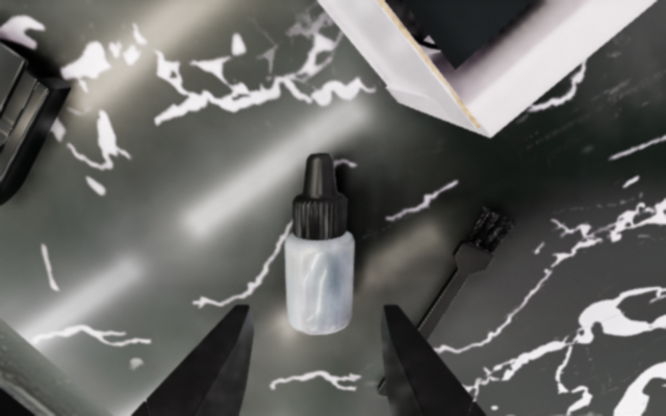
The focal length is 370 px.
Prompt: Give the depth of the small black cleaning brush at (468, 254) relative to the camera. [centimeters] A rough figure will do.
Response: About 12 cm

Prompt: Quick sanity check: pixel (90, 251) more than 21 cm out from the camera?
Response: No

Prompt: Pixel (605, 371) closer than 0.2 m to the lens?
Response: Yes

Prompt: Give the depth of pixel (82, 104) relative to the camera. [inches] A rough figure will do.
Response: About 4 in

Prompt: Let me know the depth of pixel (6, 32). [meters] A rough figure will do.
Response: About 0.10 m

